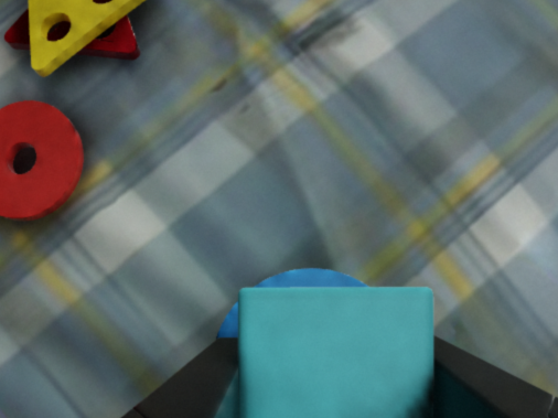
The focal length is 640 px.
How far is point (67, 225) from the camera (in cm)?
22.1
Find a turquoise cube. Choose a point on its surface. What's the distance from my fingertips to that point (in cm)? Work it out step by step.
Where the fingertips would meet: at (316, 364), depth ~ 11.4 cm
Turquoise cube: at (331, 357), depth ~ 9.5 cm
Ahead = object depth - fingertip depth = 9.5 - 11.4 = -1.9 cm
Right of the fingertips ~ 0.1 cm
Down from the fingertips ~ -0.4 cm
Straight-line distance = sqrt(ahead**2 + right**2 + down**2) = sqrt((-1.9)**2 + 0.1**2 + (-0.4)**2) = 1.9 cm
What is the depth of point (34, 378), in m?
0.217
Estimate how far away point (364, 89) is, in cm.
23.0
